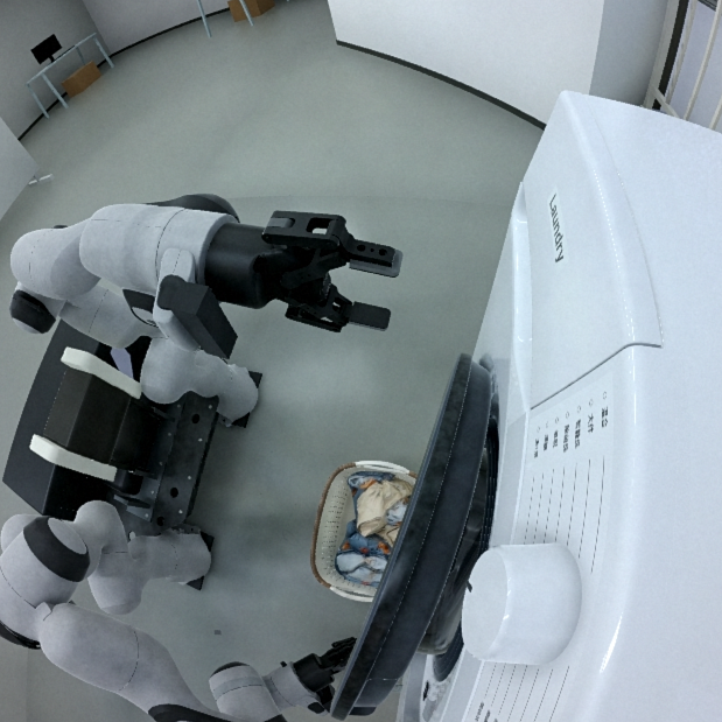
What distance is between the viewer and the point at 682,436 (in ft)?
0.32

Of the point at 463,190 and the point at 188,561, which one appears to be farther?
the point at 463,190

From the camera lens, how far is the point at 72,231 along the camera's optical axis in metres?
0.41

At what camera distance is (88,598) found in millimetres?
863

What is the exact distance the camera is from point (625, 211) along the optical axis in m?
0.14

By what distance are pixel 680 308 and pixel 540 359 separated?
0.297 ft

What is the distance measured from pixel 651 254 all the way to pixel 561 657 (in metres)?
0.17

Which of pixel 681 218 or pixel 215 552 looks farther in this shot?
pixel 215 552

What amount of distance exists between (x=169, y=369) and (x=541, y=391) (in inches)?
28.59

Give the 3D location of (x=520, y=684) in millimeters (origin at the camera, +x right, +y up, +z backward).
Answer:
(68, -138, -110)

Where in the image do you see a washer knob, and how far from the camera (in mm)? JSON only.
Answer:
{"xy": [540, 616], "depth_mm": 101}

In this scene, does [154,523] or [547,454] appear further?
[154,523]

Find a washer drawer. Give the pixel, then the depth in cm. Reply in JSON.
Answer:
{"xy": [587, 281], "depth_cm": 15.5}

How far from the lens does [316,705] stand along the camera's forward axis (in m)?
0.50

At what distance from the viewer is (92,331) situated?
639 mm

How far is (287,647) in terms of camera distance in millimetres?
775

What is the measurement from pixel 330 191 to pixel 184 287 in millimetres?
1284

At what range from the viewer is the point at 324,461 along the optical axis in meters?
0.97

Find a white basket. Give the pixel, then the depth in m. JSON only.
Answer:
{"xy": [348, 469], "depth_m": 0.820}

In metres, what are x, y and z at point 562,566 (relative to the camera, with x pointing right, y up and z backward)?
(0.075, -0.077, -0.113)
